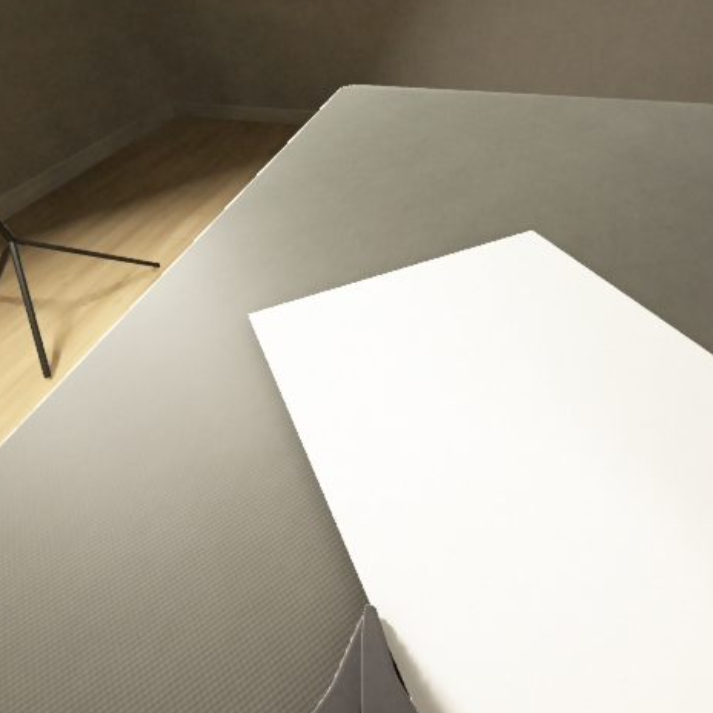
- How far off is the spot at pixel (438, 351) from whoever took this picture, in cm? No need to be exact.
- The camera is 18cm from the spot at pixel (438, 351).
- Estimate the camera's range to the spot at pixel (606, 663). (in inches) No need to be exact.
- Close to 4in.
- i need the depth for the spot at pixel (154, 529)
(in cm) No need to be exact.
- The camera is 14cm from the spot at pixel (154, 529).
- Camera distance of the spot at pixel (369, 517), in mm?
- It's about 130mm away.
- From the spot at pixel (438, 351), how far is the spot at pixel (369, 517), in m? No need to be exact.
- I get 0.09m.
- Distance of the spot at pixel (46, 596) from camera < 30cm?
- Yes.
